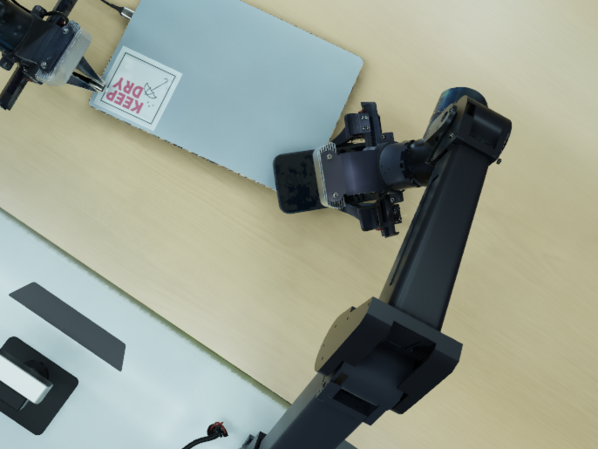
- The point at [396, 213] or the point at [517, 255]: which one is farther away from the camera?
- The point at [517, 255], it's more distant.
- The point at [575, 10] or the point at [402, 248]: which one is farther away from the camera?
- The point at [575, 10], it's more distant.
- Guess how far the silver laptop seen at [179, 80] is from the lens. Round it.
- Approximately 32 inches.
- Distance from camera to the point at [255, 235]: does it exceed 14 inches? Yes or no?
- Yes.
